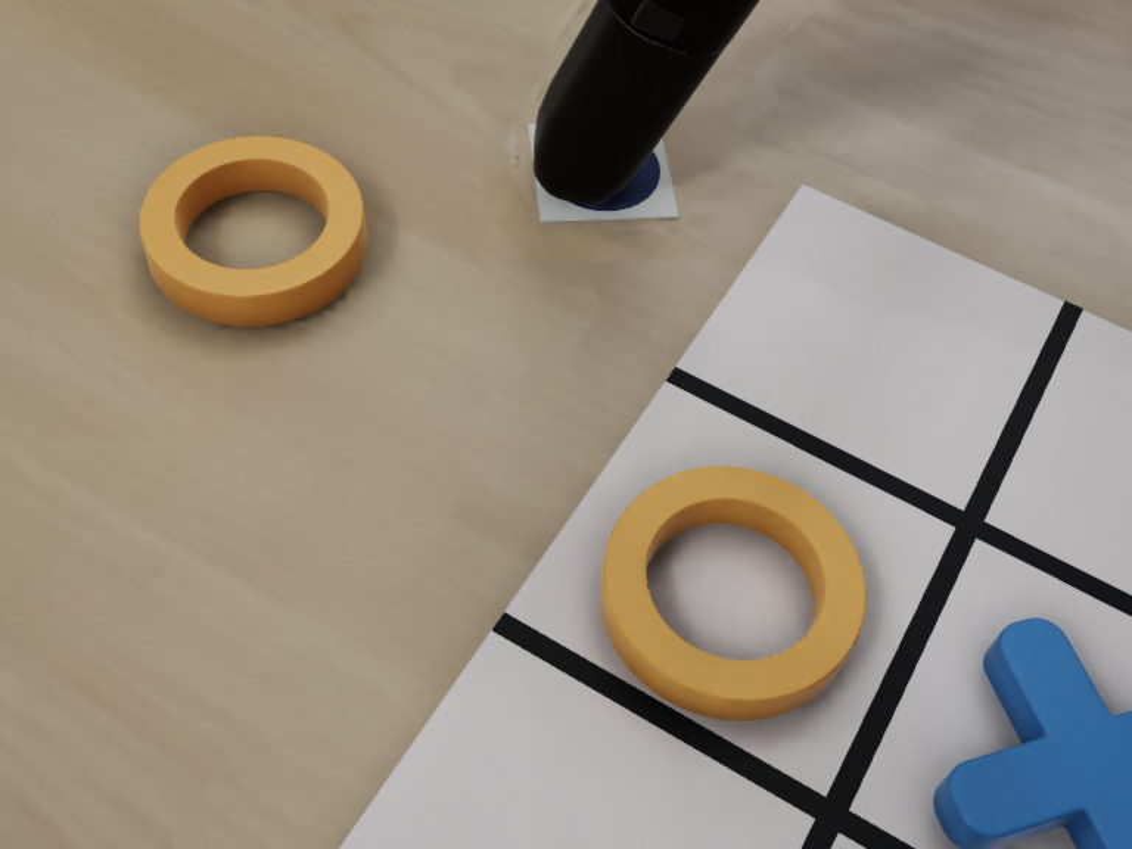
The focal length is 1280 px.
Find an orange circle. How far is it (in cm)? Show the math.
Position in the image: (643, 625)
Opposite edges: (611, 533), (850, 652)
Size in the image = √((850 - 611)² + (652 - 533)²) = 267 px
Actual size ≈ 4.1 cm
Distance from the camera = focal length × actual size / size in the image = 1280 × 4.1 / 267 = 19.7 cm
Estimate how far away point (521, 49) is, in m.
0.288
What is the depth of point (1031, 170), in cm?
27.6
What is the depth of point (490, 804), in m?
0.188
